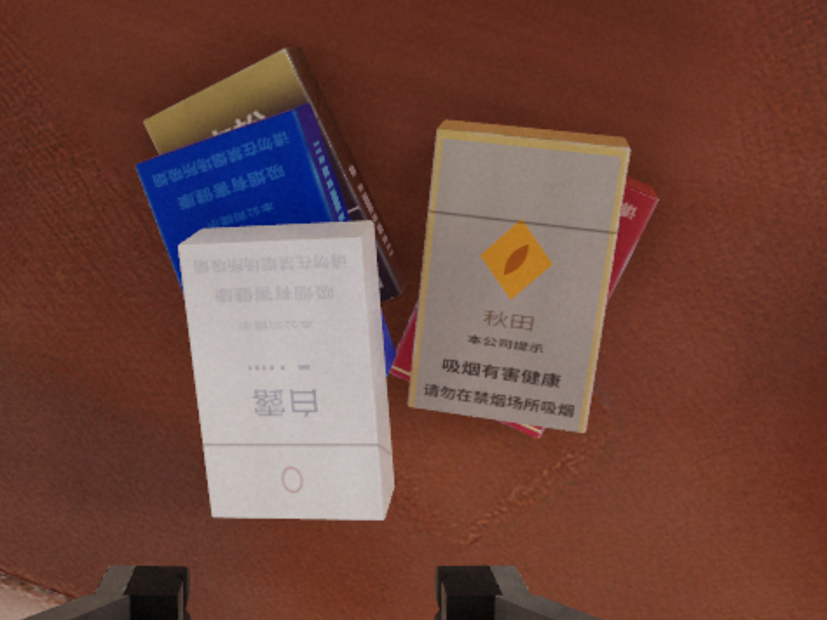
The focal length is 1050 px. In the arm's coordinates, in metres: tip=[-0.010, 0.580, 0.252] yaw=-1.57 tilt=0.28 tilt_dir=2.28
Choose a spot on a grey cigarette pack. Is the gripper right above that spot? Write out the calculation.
Grey cigarette pack: pixel (519, 240)
Where the gripper would land: (414, 338)
Gap right in the image ≈ 0.033 m
Gap up in the image ≈ 0.041 m
Image right, in the arm's axes = (cos(yaw), sin(yaw)) = (cos(-1.57), sin(-1.57)) = (0.001, -1.000)
Image up, in the arm's axes = (-sin(yaw), cos(yaw)) = (1.000, 0.001)
Move = gap right × image right + gap up × image up = 0.033 × (0.001, -1.000) + 0.041 × (1.000, 0.001) = (0.041, -0.033) m
New position = tip + move = (-0.010, 0.580) + (0.041, -0.033) = (0.031, 0.547) m
Length of the move = √(0.041² + (-0.033)²) = 0.053 m
Lined up (within 0.02 m)? 0.053 ≥ 0.02, so no
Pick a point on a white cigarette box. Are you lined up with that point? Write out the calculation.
White cigarette box: pixel (264, 344)
Where the gripper would land: (414, 338)
Gap right in the image ≈ -0.040 m
Gap up in the image ≈ 0.011 m
Image right, in the arm's axes = (cos(yaw), sin(yaw)) = (cos(-1.57), sin(-1.57)) = (0.001, -1.000)
Image up, in the arm's axes = (-sin(yaw), cos(yaw)) = (1.000, 0.001)
Move = gap right × image right + gap up × image up = -0.040 × (0.001, -1.000) + 0.011 × (1.000, 0.001) = (0.011, 0.040) m
New position = tip + move = (-0.010, 0.580) + (0.011, 0.040) = (0.001, 0.620) m
Length of the move = √(0.011² + 0.040²) = 0.041 m
Lined up (within 0.02 m)? 0.041 ≥ 0.02, so no
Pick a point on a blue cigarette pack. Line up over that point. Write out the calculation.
Blue cigarette pack: pixel (184, 192)
Where the gripper would land: (414, 338)
Gap right in the image ≈ -0.071 m
Gap up in the image ≈ 0.051 m
Image right, in the arm's axes = (cos(yaw), sin(yaw)) = (cos(-1.57), sin(-1.57)) = (0.001, -1.000)
Image up, in the arm's axes = (-sin(yaw), cos(yaw)) = (1.000, 0.001)
Move = gap right × image right + gap up × image up = -0.071 × (0.001, -1.000) + 0.051 × (1.000, 0.001) = (0.051, 0.071) m
New position = tip + move = (-0.010, 0.580) + (0.051, 0.071) = (0.041, 0.651) m
Length of the move = √(0.051² + 0.071²) = 0.087 m
Lined up already (within 0.02 m)? 0.087 ≥ 0.02, so no
